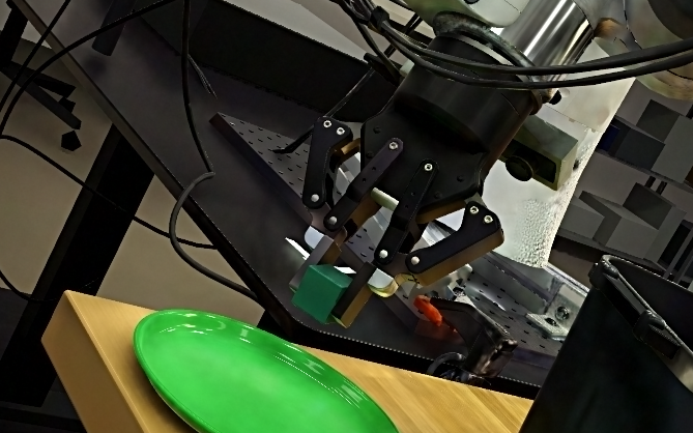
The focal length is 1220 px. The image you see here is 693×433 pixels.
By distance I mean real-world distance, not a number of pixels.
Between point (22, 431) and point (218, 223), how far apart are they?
1.15 meters

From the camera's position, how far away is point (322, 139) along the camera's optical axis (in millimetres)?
739

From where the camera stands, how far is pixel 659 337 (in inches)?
23.50

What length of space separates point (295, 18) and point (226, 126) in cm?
57.0

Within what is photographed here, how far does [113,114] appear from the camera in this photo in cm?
120.2

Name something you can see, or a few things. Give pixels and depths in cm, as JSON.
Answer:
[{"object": "green plate", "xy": [270, 398], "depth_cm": 71.5}, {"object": "green block", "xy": [319, 296], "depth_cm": 70.5}]

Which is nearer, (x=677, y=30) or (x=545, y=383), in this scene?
(x=677, y=30)

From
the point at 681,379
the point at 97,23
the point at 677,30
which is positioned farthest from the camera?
the point at 97,23

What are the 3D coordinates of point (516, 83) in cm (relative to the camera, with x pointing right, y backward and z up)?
(8.8, -63.4, 6.9)

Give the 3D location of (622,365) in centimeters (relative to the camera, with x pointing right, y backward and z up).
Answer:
(14.5, -64.2, -7.8)

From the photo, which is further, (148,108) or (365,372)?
(148,108)

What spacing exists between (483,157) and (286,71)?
100.9 cm

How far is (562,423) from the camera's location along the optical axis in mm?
680

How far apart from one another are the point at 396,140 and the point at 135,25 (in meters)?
1.01

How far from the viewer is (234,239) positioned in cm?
98.5

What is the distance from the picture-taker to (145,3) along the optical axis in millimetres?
1735

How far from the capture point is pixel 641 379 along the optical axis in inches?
24.38

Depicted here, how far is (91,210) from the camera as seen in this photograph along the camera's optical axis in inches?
70.92
